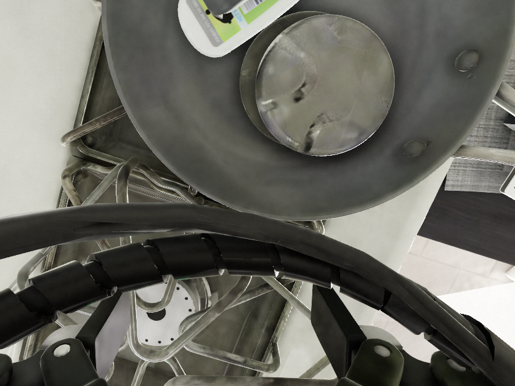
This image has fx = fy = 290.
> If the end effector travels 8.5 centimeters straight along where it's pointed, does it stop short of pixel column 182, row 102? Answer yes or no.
No
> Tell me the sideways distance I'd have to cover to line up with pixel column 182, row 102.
Left by 2.5 centimeters
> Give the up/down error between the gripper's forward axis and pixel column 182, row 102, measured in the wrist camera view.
Up by 9.6 centimeters
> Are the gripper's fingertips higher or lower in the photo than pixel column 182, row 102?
Lower
